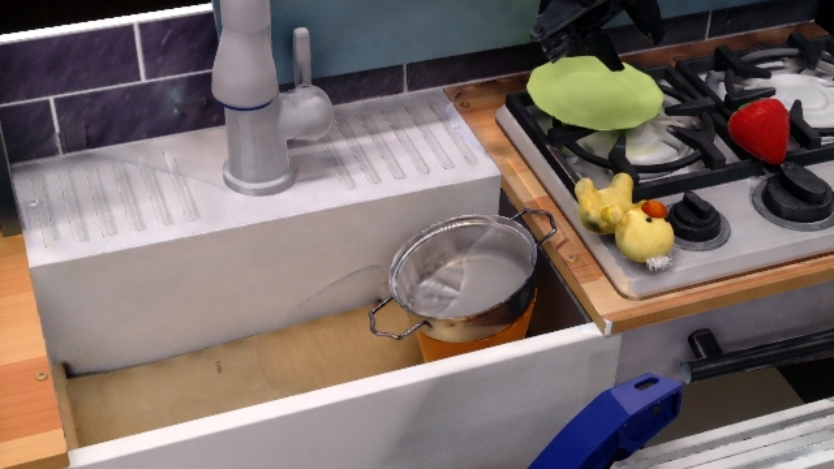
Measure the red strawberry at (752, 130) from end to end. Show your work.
True size ≈ 4.0 cm
Opposite edges: (728, 130), (789, 130)
Size in the image = 789 − 728 = 61 px
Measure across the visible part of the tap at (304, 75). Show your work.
True size ≈ 7.5 cm
Opposite edges: (297, 28), (315, 139)
Size in the image = √((315 − 297)² + (139 − 28)²) = 112 px
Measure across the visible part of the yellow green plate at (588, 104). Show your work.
True size ≈ 9.6 cm
Opposite edges: (529, 79), (661, 107)
Size in the image = √((661 − 529)² + (107 − 79)²) = 135 px
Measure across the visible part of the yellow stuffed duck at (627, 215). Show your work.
True size ≈ 7.0 cm
Opposite edges: (578, 182), (672, 246)
Size in the image = √((672 − 578)² + (246 − 182)²) = 114 px
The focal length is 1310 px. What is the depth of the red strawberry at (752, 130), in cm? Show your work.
Distance = focal length × true size / size in the image = 1310 × 4.0 / 61 = 85.9 cm
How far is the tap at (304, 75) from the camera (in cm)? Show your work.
Distance = focal length × true size / size in the image = 1310 × 7.5 / 112 = 87.7 cm
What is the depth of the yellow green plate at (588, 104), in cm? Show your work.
Distance = focal length × true size / size in the image = 1310 × 9.6 / 135 = 93.2 cm
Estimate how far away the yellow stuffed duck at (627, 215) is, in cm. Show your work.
Distance = focal length × true size / size in the image = 1310 × 7.0 / 114 = 80.4 cm
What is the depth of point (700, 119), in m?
0.930
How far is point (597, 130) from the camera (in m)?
0.908
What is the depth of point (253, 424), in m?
0.745
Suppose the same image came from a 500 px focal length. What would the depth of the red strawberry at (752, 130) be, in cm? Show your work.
Distance = focal length × true size / size in the image = 500 × 4.0 / 61 = 32.8 cm
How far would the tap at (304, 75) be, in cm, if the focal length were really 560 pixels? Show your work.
Distance = focal length × true size / size in the image = 560 × 7.5 / 112 = 37.5 cm
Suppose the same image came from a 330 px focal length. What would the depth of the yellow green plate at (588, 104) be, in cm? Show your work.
Distance = focal length × true size / size in the image = 330 × 9.6 / 135 = 23.5 cm
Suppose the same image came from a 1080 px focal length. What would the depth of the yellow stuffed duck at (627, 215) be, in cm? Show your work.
Distance = focal length × true size / size in the image = 1080 × 7.0 / 114 = 66.3 cm
